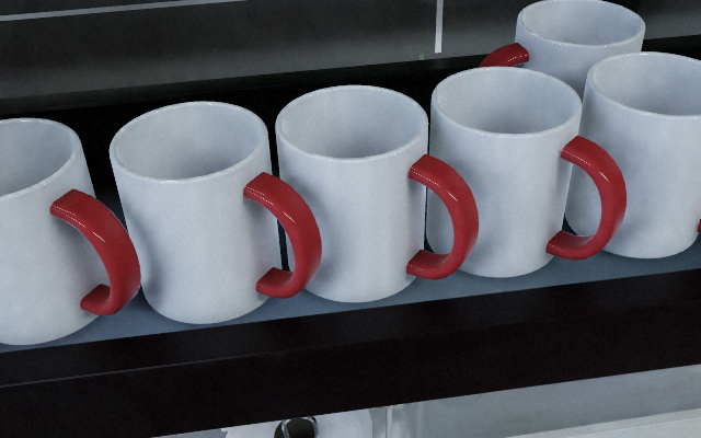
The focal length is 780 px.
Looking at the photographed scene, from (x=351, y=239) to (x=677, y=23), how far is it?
1.498ft

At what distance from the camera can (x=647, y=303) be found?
428 millimetres

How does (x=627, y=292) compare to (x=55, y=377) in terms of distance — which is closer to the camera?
(x=55, y=377)

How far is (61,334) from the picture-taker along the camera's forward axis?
42.4cm

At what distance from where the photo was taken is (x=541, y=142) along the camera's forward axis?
0.403m

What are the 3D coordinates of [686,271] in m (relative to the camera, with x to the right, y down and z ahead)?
(0.194, 0.030, 0.450)

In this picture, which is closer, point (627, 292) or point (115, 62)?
point (627, 292)

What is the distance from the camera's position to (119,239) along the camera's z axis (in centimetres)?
38.8

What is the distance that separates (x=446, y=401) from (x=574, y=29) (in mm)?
549

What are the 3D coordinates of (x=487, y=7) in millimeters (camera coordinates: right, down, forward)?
(118, -182, 670)

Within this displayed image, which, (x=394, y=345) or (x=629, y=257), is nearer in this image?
(x=394, y=345)

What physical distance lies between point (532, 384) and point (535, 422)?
0.608m

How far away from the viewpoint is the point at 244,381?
41.4cm

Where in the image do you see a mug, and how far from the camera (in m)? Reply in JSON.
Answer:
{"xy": [353, 198], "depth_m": 0.398}

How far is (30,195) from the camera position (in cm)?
37.4

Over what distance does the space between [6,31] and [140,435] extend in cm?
36.7

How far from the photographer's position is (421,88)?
65.1 cm

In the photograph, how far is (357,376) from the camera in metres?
0.424
